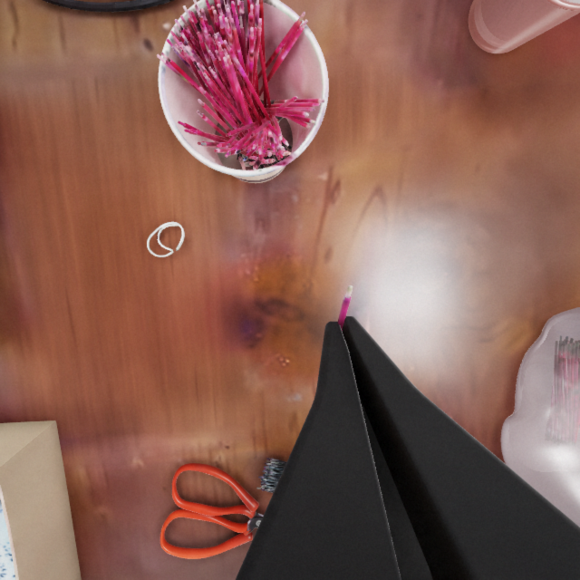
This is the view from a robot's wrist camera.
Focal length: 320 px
The red handled scissors at (255, 517) lies at a distance from pixel (122, 285) of about 0.212 metres.
The distance between the lens and the red handled scissors at (255, 517) is 0.262 metres.
Pixel (531, 54) is at a depth of 0.223 metres.
